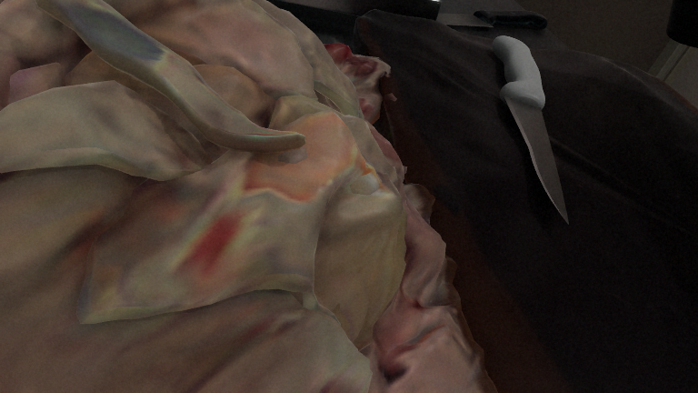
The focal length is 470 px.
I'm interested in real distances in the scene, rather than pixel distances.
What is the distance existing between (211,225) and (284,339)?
0.037 m

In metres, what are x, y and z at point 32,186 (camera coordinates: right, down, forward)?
(-0.068, -0.002, 0.100)

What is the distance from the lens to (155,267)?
0.109m

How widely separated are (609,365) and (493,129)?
0.589ft

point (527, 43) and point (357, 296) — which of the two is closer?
point (357, 296)

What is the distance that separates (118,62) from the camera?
0.110 metres

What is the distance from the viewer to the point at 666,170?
35.8 cm

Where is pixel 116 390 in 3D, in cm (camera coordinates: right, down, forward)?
(-6.4, 5.3, 12.8)

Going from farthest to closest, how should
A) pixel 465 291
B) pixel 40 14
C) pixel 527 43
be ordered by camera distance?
pixel 527 43
pixel 465 291
pixel 40 14

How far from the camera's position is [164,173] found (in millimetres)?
104

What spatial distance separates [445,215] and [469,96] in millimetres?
155

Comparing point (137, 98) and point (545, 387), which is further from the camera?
point (545, 387)

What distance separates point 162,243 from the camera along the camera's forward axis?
0.112m

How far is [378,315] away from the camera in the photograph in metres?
0.160

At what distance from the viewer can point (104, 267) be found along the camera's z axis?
11.1 cm

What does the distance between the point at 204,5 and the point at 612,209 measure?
265 mm

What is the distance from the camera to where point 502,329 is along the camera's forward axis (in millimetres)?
201

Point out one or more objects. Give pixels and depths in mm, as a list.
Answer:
- white handled knife (517, 94): 361 mm
- black handled knife (536, 22): 694 mm
